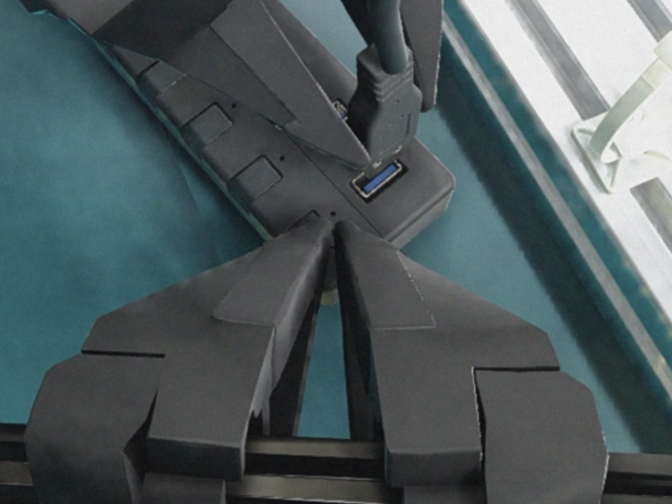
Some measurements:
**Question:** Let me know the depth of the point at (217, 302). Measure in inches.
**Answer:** 4.1 inches.

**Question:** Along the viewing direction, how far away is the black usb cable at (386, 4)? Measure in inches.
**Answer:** 4.5 inches.

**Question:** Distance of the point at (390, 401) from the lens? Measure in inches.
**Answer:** 3.4 inches.

